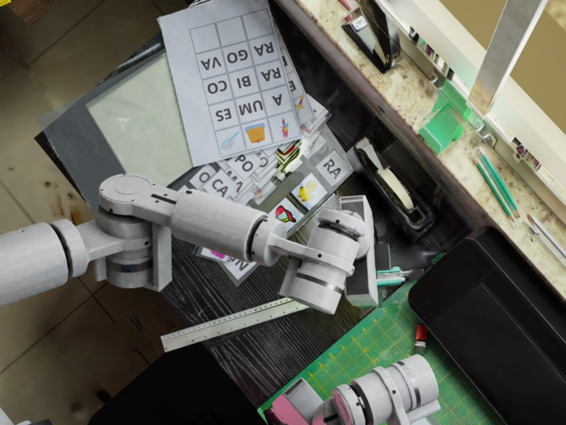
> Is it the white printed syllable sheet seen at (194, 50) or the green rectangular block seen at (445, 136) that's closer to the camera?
green rectangular block
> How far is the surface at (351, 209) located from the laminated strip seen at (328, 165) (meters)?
0.36
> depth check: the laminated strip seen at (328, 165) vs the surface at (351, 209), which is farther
laminated strip seen at (328, 165)
